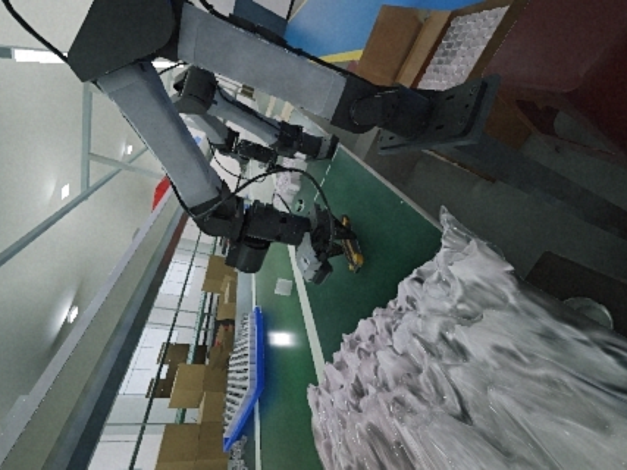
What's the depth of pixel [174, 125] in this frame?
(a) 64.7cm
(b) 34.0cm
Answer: b
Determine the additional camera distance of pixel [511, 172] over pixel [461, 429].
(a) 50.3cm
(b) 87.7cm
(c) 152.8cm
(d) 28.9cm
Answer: d
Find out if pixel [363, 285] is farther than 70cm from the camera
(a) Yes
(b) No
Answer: b
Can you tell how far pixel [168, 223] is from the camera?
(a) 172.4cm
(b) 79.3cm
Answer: b
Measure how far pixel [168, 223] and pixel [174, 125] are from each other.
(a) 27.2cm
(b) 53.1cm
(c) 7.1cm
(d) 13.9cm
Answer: b
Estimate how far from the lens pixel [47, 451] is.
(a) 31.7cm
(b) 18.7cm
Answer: a
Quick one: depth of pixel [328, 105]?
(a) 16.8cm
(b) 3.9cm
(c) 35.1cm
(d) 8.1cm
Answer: c
